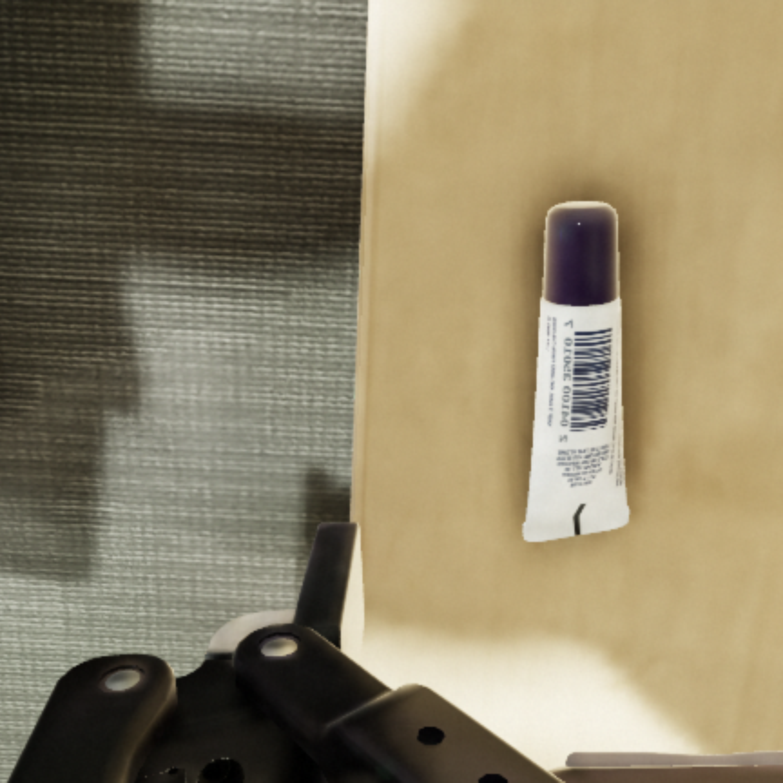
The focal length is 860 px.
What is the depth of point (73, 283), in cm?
98.0
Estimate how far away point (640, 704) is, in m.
0.24
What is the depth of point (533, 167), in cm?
20.0
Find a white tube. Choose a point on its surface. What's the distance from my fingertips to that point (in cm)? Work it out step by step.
Where the fingertips would meet: at (586, 536), depth ≈ 16.9 cm
White tube: at (586, 419), depth ≈ 20.1 cm
Ahead = object depth − fingertip depth = 20.1 − 16.9 = 3.2 cm
Right of the fingertips ≈ 0.6 cm
Down from the fingertips ≈ -2.2 cm
Distance = √(ahead² + right² + down²) = √(3.2² + 0.6² + (-2.2)²) = 3.9 cm
